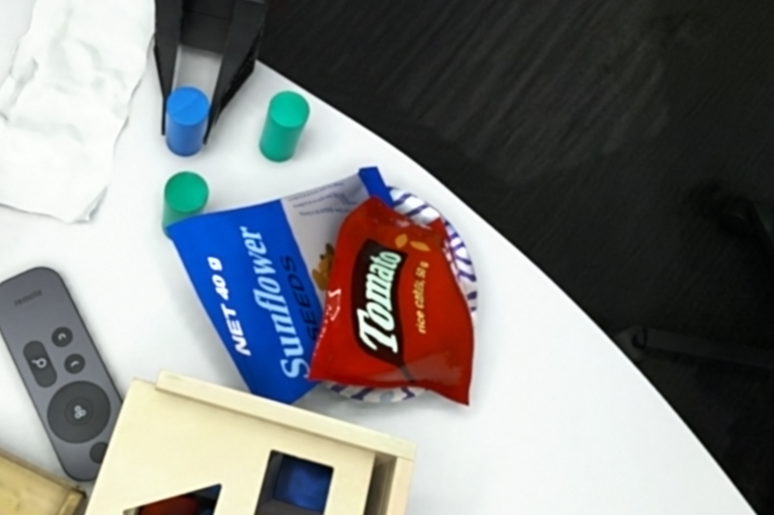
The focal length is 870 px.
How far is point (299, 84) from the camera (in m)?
1.612
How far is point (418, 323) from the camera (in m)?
0.541
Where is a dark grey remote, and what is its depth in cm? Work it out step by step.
Location: (69, 349)
Edges: (27, 390), (100, 356)
Apparent size = sqrt((100 - 27)^2 + (390 - 356)^2) = 81 px
Physical size ≈ 4.9 cm
Distance = focal length * physical size / apparent size = 870 * 4.9 / 81 = 52.6 cm
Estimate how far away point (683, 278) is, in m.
1.598
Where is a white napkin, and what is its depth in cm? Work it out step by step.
Location: (73, 87)
Edges: (6, 76), (126, 116)
Apparent size = sqrt((126 - 6)^2 + (116 - 76)^2) = 126 px
Physical size ≈ 9.2 cm
Distance = focal length * physical size / apparent size = 870 * 9.2 / 126 = 63.5 cm
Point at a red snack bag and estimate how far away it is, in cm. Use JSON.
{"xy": [398, 299], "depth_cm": 53.5}
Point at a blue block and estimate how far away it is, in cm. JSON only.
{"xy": [184, 101], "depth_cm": 60.2}
